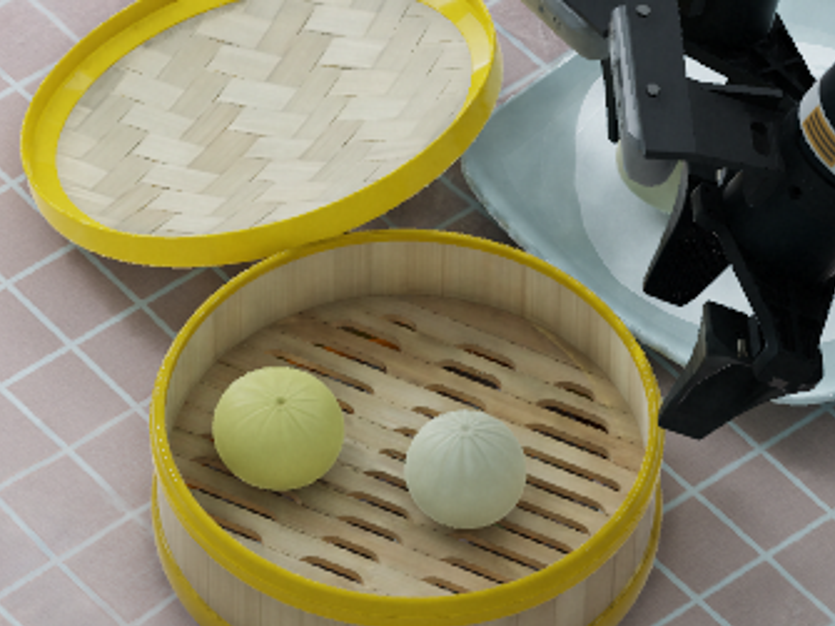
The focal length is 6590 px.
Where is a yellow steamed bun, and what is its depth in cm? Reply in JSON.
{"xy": [272, 405], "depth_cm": 282.8}
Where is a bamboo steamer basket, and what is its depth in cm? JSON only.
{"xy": [330, 305], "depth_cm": 291.7}
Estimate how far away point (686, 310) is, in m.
2.941
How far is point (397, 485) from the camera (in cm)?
288.3
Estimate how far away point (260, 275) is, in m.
2.879
